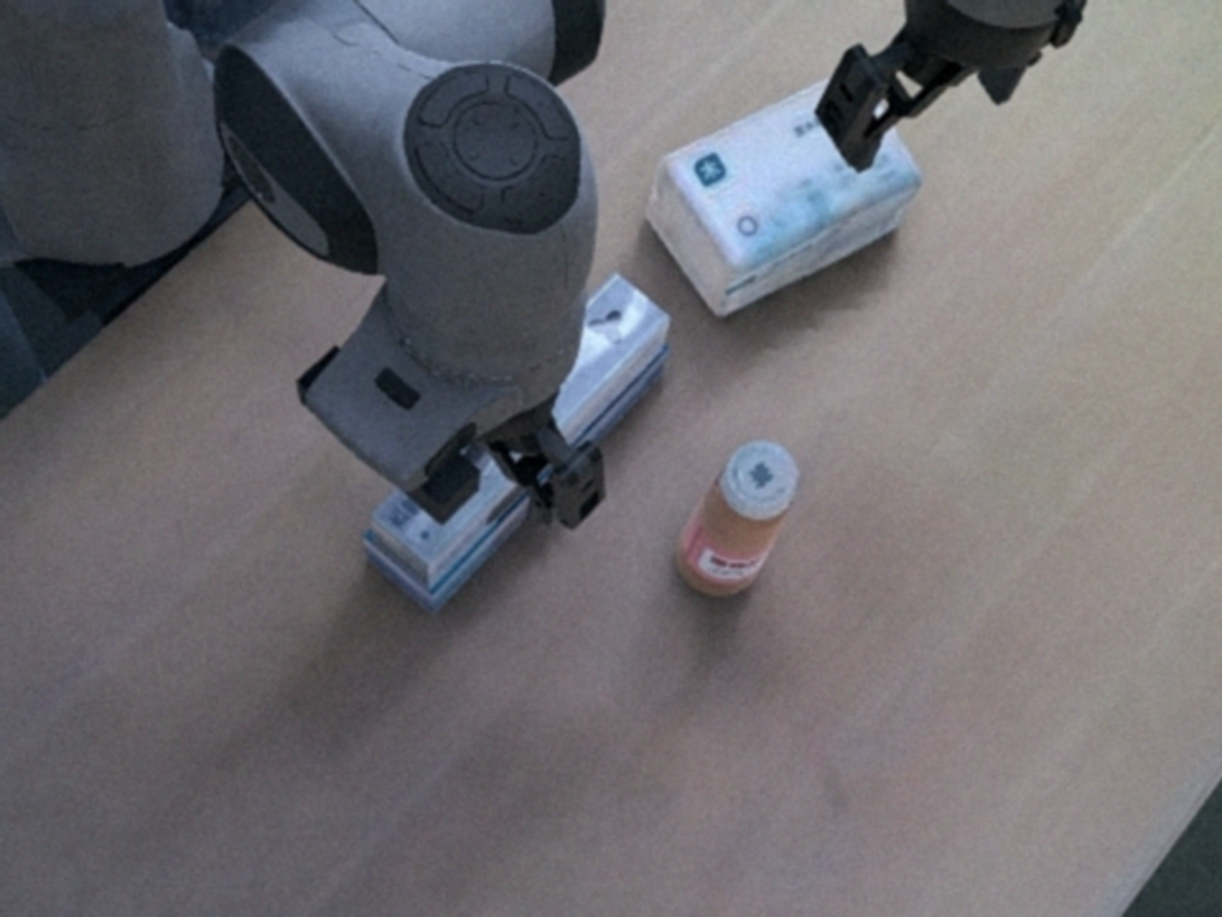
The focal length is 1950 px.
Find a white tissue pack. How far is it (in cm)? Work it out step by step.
Position in the image: (749, 225)
Edge pixels: (668, 249), (898, 134)
Apparent span = sqrt((898 - 668)^2 + (249 - 134)^2) = 257 px
True span ≈ 16.4 cm
Depth = focal length * true span / apparent span = 1950 * 16.4 / 257 = 124.4 cm
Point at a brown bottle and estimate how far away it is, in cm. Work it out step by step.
Position in the image: (716, 536)
Edge pixels: (691, 517), (765, 559)
Apparent span = sqrt((765 - 691)^2 + (559 - 517)^2) = 85 px
True span ≈ 5.0 cm
Depth = focal length * true span / apparent span = 1950 * 5.0 / 85 = 114.7 cm
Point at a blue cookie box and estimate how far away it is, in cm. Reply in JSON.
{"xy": [479, 551], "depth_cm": 115.1}
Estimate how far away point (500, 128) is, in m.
0.76
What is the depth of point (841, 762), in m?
1.18
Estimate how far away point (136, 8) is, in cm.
101.5
